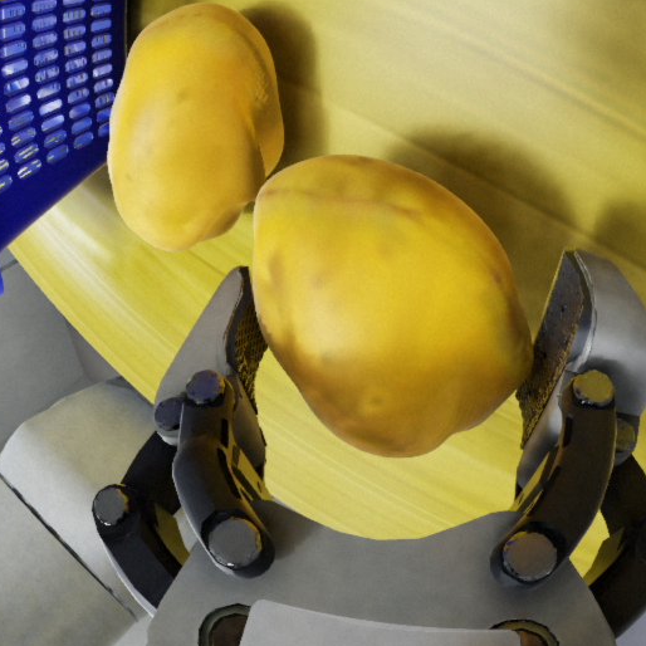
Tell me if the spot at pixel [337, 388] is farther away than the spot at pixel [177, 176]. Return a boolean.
False
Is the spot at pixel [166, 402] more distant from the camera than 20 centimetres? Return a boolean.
False
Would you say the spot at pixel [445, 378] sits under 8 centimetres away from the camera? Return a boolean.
False
